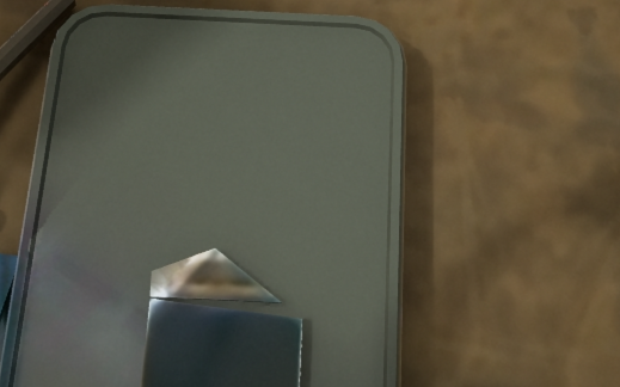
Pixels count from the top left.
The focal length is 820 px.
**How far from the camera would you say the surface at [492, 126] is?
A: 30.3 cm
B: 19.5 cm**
B

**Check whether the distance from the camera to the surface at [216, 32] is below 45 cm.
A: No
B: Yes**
B

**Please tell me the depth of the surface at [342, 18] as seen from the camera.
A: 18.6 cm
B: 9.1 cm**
A

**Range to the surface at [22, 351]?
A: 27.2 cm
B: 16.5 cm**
B

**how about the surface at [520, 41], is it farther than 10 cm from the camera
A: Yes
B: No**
A

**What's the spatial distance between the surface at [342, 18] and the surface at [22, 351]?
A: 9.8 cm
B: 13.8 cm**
A

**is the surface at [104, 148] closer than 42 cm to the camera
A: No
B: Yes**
B

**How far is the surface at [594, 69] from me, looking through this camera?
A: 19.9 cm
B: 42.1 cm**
A

